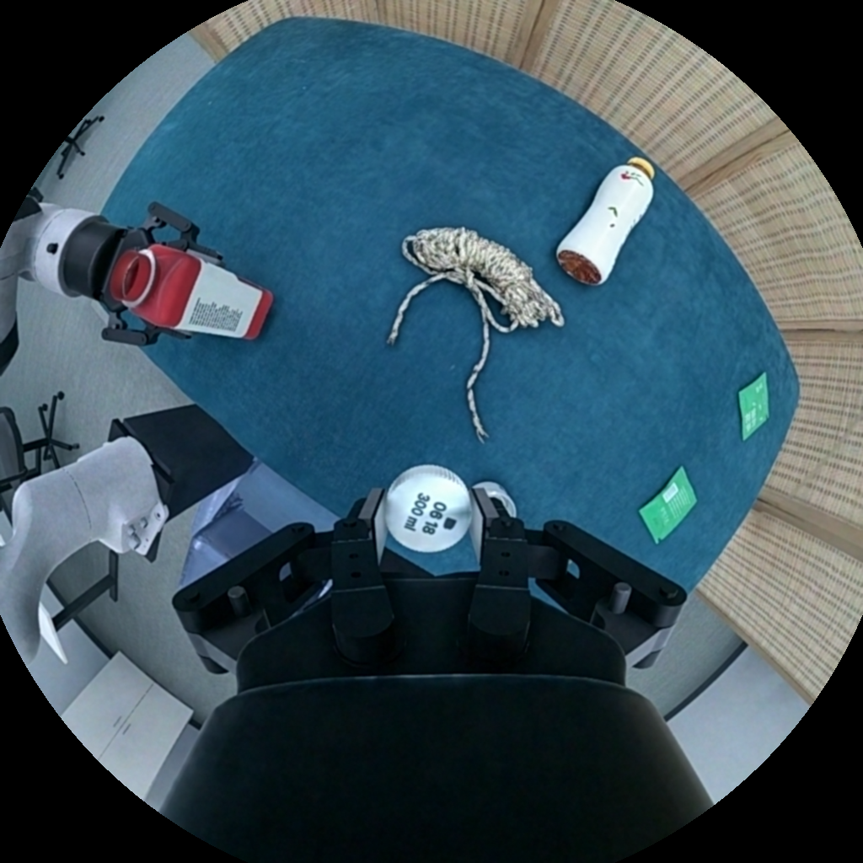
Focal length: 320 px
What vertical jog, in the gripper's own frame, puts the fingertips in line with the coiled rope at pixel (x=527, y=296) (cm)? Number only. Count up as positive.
14.6
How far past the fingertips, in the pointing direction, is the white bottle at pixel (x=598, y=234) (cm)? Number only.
15.2
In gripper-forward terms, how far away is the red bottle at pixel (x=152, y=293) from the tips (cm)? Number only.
2.7
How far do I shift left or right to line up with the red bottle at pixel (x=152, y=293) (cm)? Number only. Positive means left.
19.2
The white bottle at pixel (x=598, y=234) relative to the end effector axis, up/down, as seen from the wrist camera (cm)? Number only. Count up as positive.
22.1
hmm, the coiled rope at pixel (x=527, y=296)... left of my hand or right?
right
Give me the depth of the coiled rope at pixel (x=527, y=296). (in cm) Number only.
29.8
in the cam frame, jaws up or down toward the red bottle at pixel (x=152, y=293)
up
